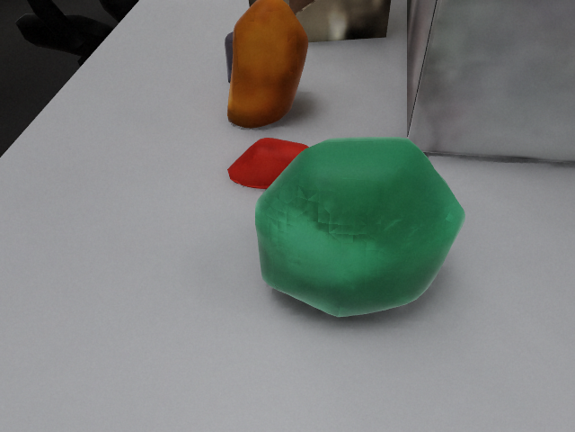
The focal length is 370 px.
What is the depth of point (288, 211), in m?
0.131
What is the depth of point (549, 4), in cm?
17.5
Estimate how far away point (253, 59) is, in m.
0.247
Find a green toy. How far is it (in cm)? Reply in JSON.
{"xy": [317, 236], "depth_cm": 12.9}
